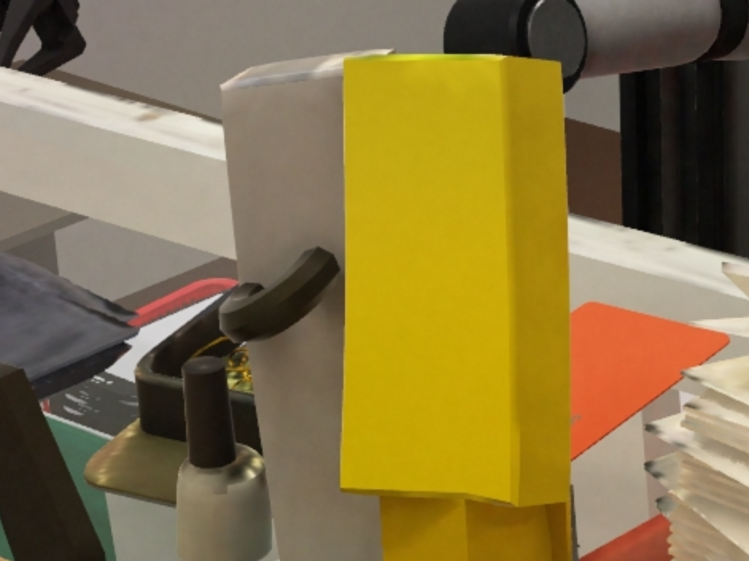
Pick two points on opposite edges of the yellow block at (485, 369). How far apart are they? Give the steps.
True size ≈ 6.8 cm
Opposite edges: (343, 375), (570, 366)
Size in pixels = √((570 - 343)² + (375 - 366)²) = 227 px
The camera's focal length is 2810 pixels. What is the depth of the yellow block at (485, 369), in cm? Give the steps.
Distance = focal length × true size / size in pixels = 2810 × 6.8 / 227 = 84.2 cm
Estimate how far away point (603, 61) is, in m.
1.589
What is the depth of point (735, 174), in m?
2.126
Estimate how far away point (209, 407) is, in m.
0.941
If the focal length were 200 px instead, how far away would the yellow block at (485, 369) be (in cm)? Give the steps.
Distance = focal length × true size / size in pixels = 200 × 6.8 / 227 = 6.0 cm
